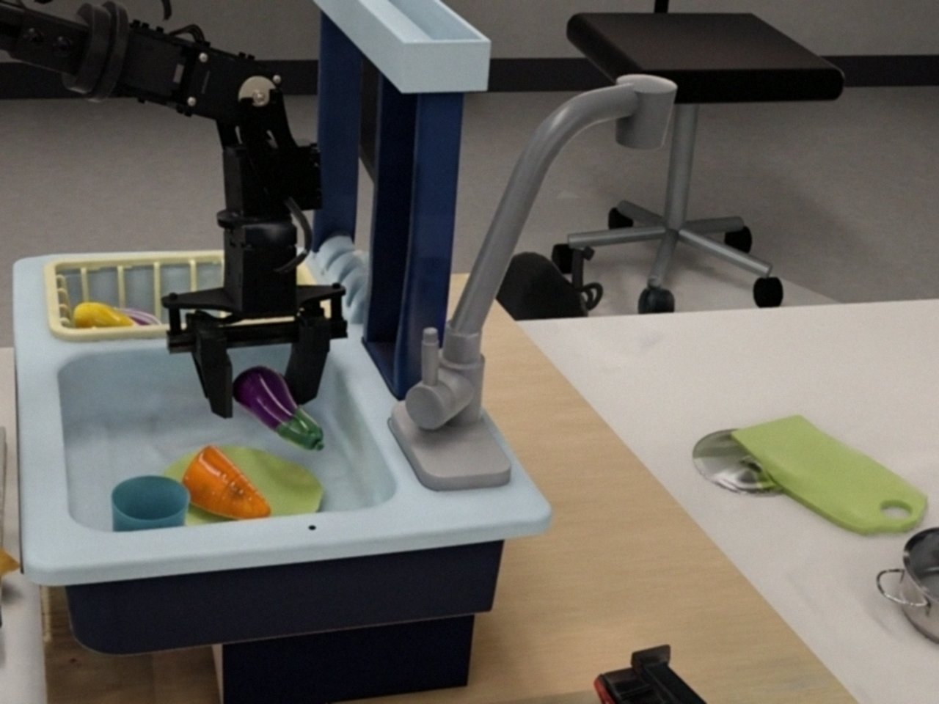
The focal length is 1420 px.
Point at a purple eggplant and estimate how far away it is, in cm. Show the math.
Location: (271, 402)
Endpoints: (267, 427), (293, 396)
Size in pixels = √((293 − 267)² + (427 − 396)²) = 40 px
Physical size ≈ 2.3 cm
Depth = focal length × physical size ÷ size in pixels = 1420 × 2.3 ÷ 40 = 81.6 cm
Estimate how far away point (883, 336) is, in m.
1.213
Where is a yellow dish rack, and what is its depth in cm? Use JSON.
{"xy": [192, 258], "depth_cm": 91.0}
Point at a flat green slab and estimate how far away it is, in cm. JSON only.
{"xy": [805, 460], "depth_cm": 101.2}
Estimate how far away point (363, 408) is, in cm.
75.9
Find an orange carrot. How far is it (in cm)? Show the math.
Location: (233, 490)
Endpoints: (208, 511), (244, 474)
Size in pixels = √((244 − 208)² + (511 − 474)²) = 52 px
Physical size ≈ 2.6 cm
Depth = focal length × physical size ÷ size in pixels = 1420 × 2.6 ÷ 52 = 71.0 cm
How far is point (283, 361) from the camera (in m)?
0.830
